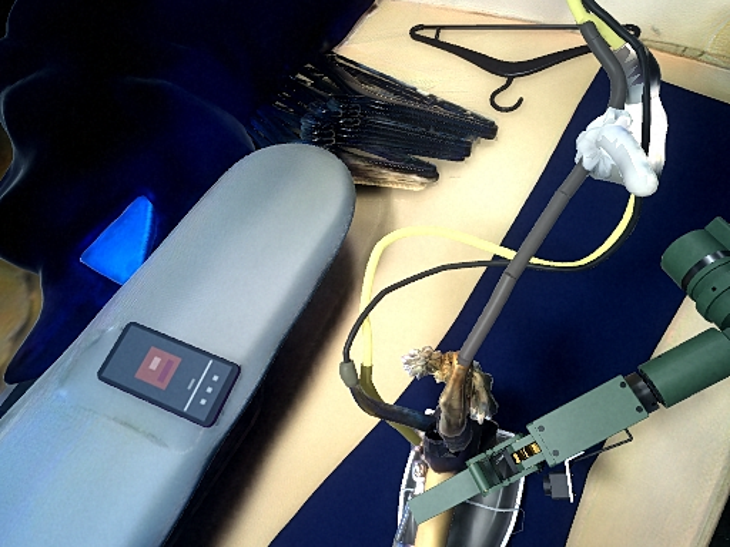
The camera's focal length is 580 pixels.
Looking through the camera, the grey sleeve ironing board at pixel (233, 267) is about 0.717 metres away.
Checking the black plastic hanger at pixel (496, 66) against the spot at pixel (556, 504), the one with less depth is the spot at pixel (556, 504).
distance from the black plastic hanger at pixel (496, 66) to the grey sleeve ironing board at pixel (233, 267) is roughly 0.546 metres
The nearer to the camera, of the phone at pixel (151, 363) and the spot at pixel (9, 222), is the phone at pixel (151, 363).
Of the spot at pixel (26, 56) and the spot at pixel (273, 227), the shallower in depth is the spot at pixel (273, 227).
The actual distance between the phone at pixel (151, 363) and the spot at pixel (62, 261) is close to 0.360 metres.
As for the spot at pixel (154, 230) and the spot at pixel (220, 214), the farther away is the spot at pixel (154, 230).
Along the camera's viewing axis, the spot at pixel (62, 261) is 0.898 metres out.
